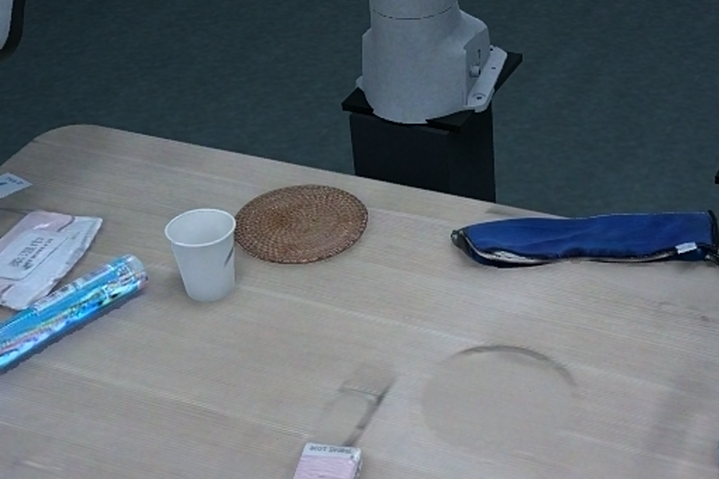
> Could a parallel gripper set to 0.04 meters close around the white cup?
No
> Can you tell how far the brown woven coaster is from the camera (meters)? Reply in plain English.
Estimated at 1.69 meters.
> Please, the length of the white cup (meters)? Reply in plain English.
I make the white cup about 0.10 meters.
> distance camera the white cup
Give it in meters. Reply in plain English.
Approximately 1.61 meters.
